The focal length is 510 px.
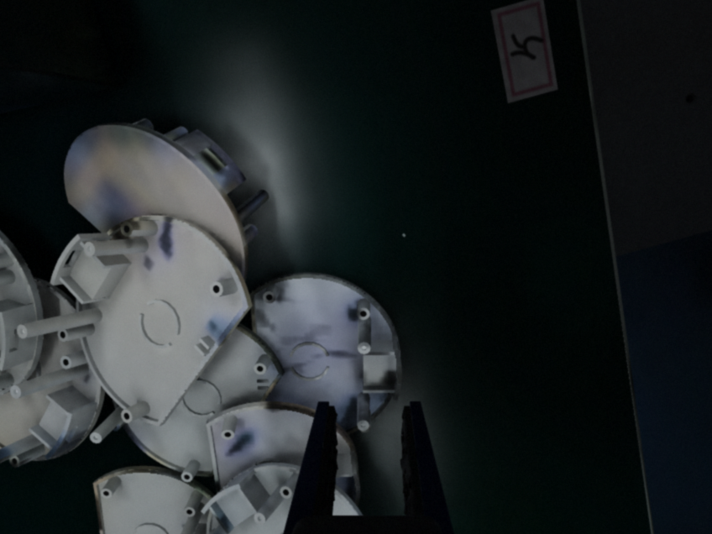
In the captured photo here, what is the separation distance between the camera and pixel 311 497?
13.1cm

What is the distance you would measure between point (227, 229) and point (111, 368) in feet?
0.27

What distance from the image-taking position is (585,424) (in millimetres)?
245

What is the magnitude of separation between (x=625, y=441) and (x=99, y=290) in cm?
25.0

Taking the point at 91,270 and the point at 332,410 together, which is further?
the point at 91,270

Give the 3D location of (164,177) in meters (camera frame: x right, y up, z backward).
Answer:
(-0.070, 0.032, -0.188)

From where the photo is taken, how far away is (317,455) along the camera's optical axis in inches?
5.78

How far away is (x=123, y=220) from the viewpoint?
0.688ft

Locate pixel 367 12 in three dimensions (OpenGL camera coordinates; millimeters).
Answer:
(5, 100, -202)

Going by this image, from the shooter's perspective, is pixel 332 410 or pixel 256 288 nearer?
pixel 332 410

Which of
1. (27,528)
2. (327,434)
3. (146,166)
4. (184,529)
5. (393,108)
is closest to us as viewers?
(327,434)

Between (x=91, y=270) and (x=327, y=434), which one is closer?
(x=327, y=434)

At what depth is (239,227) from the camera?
0.622ft

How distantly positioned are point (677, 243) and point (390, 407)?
994 mm

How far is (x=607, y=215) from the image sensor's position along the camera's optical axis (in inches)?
8.64

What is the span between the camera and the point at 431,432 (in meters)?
0.25

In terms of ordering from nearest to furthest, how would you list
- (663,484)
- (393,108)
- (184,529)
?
1. (393,108)
2. (184,529)
3. (663,484)

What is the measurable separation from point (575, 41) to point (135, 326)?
8.27 inches

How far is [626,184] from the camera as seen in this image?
63.2cm

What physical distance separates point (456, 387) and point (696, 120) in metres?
0.57

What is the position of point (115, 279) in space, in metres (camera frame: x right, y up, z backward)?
(-0.095, -0.005, -0.204)

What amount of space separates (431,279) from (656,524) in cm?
130.8

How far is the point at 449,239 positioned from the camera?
22.4 cm
